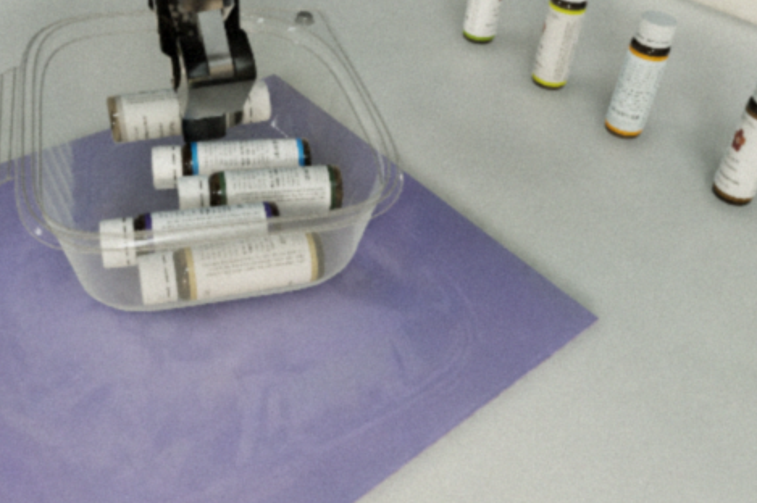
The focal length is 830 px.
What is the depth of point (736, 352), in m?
0.384
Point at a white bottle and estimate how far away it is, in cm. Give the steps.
Location: (128, 116)
Opposite edges: (141, 92), (147, 138)
Span in the image = √((147 − 141)² + (138 − 92)²) = 46 px
Physical span ≈ 2.3 cm
Depth = focal length × physical span ÷ span in the image = 830 × 2.3 ÷ 46 = 41.5 cm
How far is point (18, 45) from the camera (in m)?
0.520
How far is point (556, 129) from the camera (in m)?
0.518
